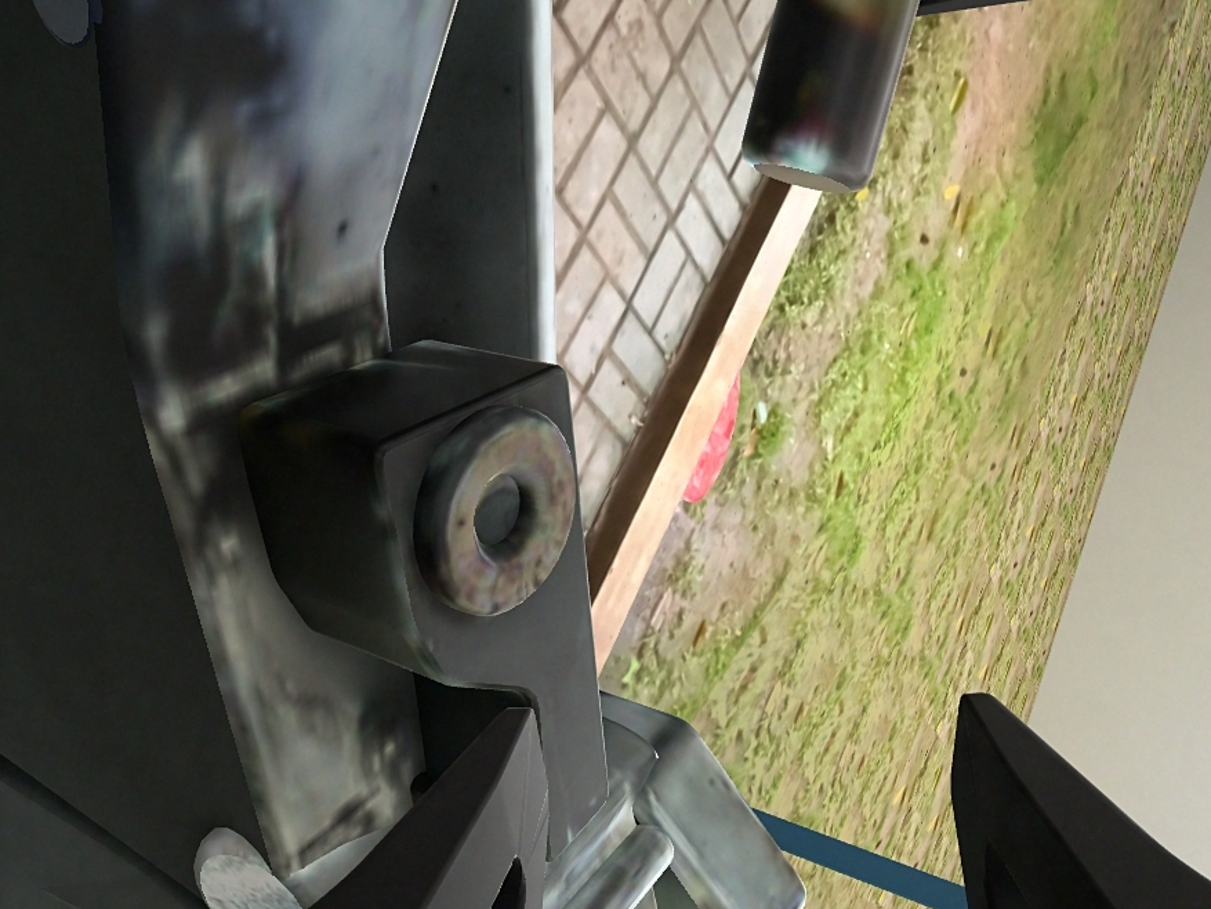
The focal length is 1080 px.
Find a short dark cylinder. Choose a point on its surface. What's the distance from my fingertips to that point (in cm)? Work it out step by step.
Where the fingertips would meet: at (747, 744), depth ≈ 11.3 cm
Short dark cylinder: at (837, 64), depth ≈ 17.4 cm
Forward = object depth − fingertip depth = 17.4 − 11.3 = 6.1 cm
Right of the fingertips ≈ 1.7 cm
Down from the fingertips ≈ -9.8 cm
Straight-line distance = √(forward² + right² + down²) = √(6.1² + 1.7² + (-9.8)²) = 11.7 cm
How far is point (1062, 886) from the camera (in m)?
0.079
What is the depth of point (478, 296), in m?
0.390
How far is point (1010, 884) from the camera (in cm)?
10.0
